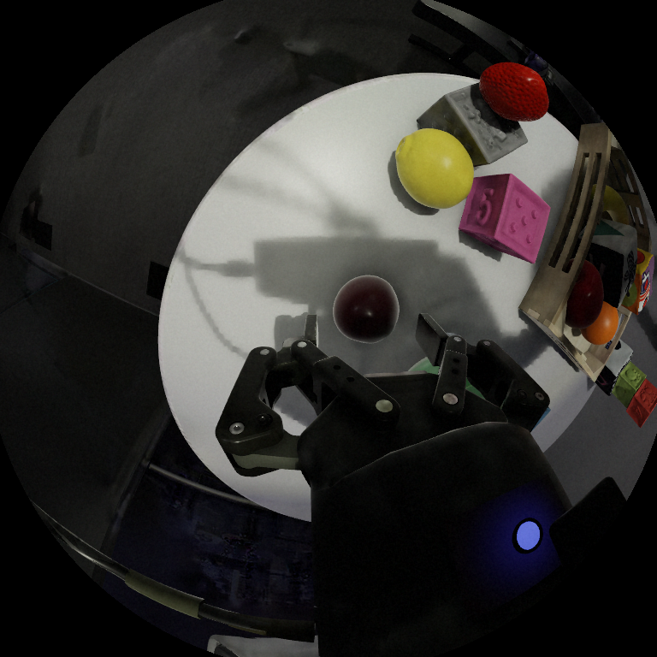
gap between jaw tips and the wooden container located at column 553, row 279? Report lengths in cm. 21.3 centimetres away.
Which one's closer to the fingers, the spot at column 352, row 252 or the spot at column 497, row 288? The answer is the spot at column 352, row 252.
Need to align with the spot at column 411, row 243: what's my horizontal and vertical correction? Report lengths in cm. Adjust 4.2 centimetres to the right and 5.6 centimetres up.
Would the spot at column 411, row 243 remain out ahead of the end effector after it moves 2.1 centimetres forward? (Y/N) Y.
